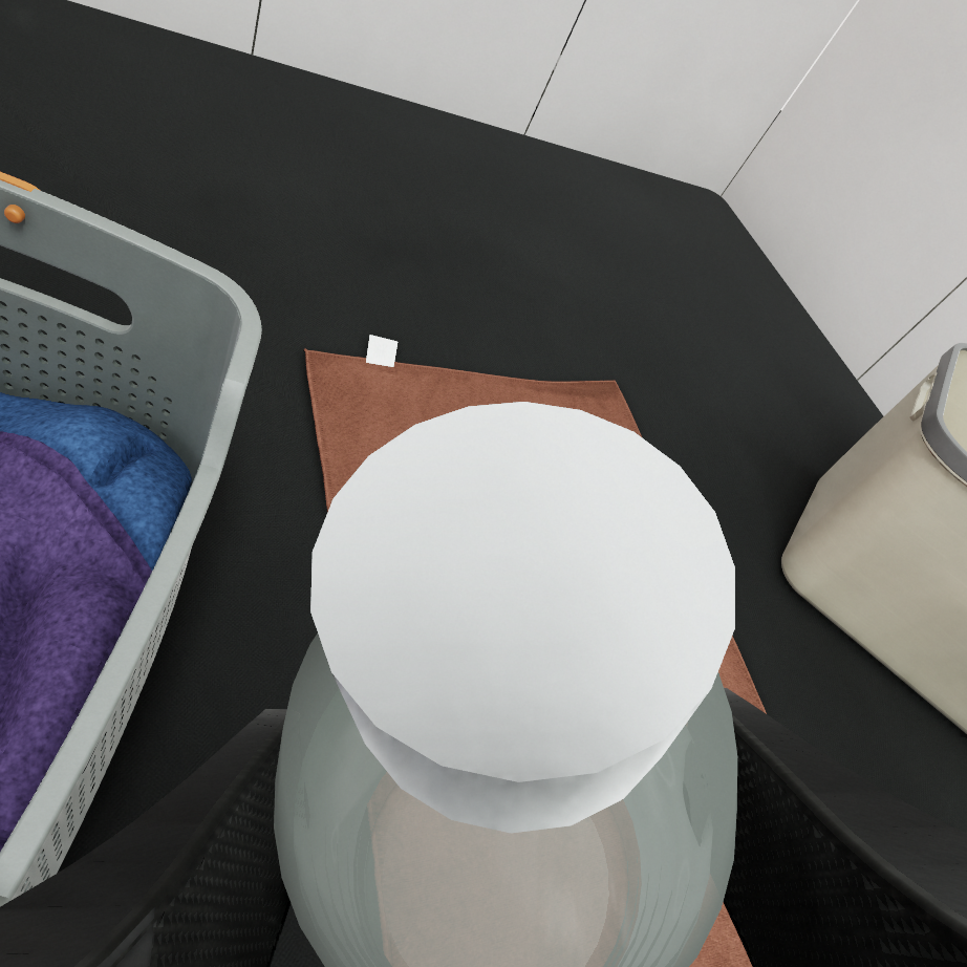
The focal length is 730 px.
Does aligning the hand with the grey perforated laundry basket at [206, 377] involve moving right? no
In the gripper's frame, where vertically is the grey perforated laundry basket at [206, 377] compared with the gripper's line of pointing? 2.7 cm up
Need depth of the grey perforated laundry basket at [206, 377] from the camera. 39.7 cm
